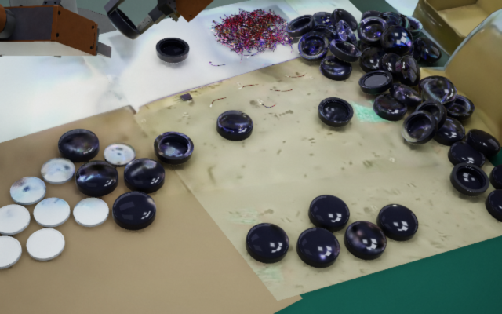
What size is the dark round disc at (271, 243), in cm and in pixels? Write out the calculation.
Actual size ≈ 6.3 cm
Edges: (245, 243), (289, 243)
Apparent size = 289 - 245 = 44 px
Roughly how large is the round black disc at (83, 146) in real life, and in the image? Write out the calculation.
Actual size ≈ 6.3 cm
Edges: (58, 146), (99, 146)
Apparent size = 99 - 58 = 41 px
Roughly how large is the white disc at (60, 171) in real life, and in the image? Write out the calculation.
Actual size ≈ 5.0 cm
Edges: (40, 171), (75, 171)
Apparent size = 75 - 40 = 35 px
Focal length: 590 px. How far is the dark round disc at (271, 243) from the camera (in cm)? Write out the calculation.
Depth = focal length · actual size / apparent size = 590 · 6.3 / 44 = 84.5 cm
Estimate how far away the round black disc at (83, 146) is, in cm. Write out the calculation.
Depth = focal length · actual size / apparent size = 590 · 6.3 / 41 = 90.7 cm
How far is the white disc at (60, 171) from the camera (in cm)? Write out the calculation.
Depth = focal length · actual size / apparent size = 590 · 5.0 / 35 = 84.3 cm
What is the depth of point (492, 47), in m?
1.10
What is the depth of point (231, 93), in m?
1.09
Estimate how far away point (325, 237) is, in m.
0.87
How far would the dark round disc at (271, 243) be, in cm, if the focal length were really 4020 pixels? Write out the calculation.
Depth = focal length · actual size / apparent size = 4020 · 6.3 / 44 = 575.6 cm
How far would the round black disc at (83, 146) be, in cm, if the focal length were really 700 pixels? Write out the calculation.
Depth = focal length · actual size / apparent size = 700 · 6.3 / 41 = 107.6 cm
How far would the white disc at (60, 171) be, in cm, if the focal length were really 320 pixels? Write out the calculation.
Depth = focal length · actual size / apparent size = 320 · 5.0 / 35 = 45.7 cm
